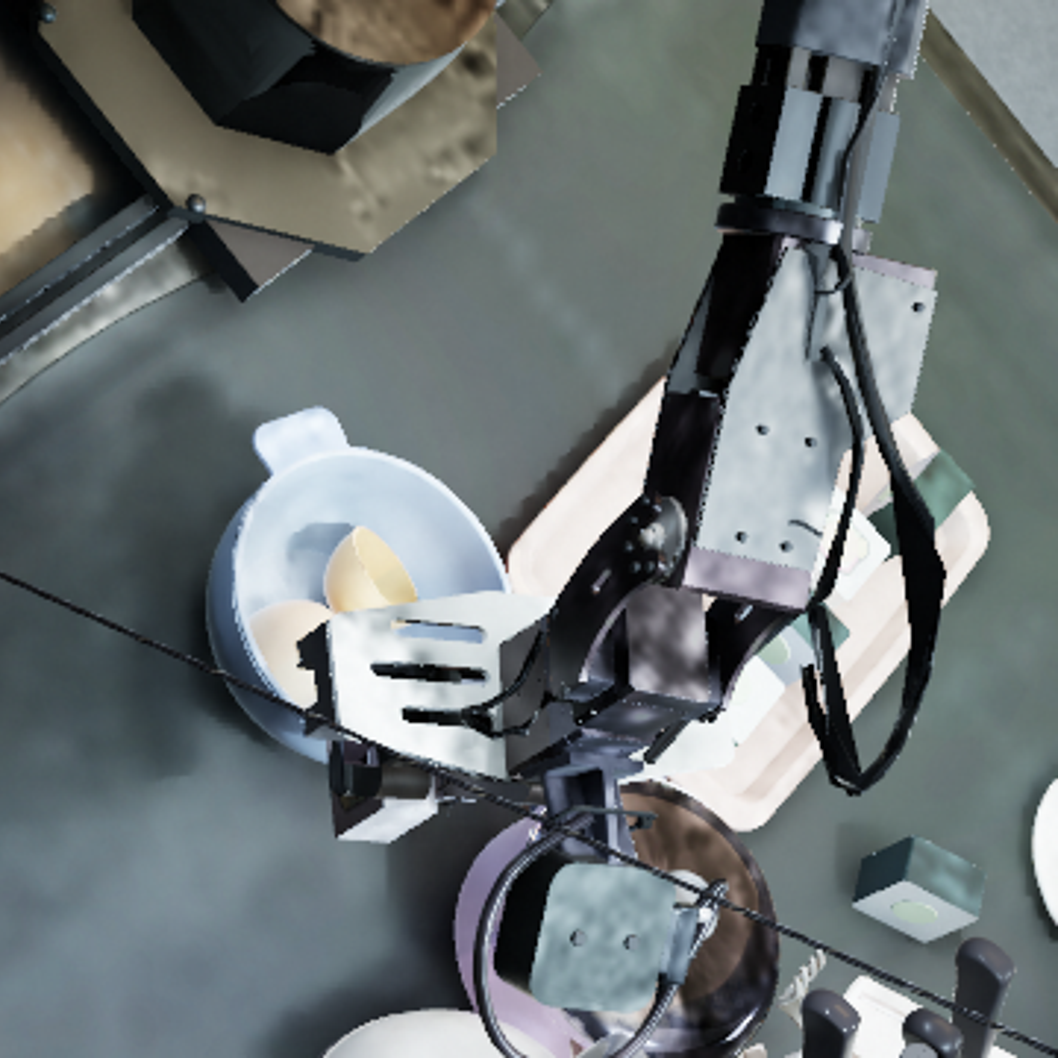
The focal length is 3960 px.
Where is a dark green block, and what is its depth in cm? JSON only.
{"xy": [927, 897], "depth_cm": 156.2}
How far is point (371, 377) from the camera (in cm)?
157.3
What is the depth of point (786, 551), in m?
1.191
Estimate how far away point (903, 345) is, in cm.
120.4
